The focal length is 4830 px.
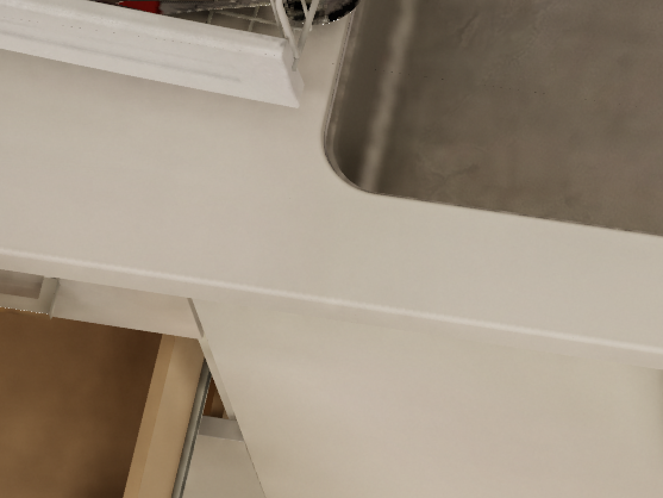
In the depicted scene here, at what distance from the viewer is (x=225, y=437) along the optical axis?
421.9 cm

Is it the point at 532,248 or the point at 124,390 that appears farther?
the point at 124,390

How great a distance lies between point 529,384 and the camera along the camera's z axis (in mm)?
3951

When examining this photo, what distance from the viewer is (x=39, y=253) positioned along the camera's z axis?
384.3 cm

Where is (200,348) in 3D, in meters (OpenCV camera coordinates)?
(-0.113, 0.085, 4.154)

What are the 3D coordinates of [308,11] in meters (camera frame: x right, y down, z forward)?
(-0.018, -0.186, 3.791)

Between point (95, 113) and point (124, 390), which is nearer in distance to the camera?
point (95, 113)

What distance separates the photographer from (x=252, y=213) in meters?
3.83

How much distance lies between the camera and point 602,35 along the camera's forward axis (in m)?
4.01

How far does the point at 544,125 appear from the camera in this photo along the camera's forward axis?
3.98 metres

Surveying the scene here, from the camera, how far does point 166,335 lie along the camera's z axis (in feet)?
13.31

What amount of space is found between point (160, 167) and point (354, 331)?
21.3 centimetres

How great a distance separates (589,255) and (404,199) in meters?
0.16

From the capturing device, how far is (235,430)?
13.848ft

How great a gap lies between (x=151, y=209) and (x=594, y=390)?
1.299 feet

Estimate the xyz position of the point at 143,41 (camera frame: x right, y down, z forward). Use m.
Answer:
(-0.147, -0.162, 3.778)

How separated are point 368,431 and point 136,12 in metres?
0.53

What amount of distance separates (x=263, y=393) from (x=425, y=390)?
16.1 centimetres

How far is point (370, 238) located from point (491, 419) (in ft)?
0.97

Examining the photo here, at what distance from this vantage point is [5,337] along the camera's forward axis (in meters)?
4.23
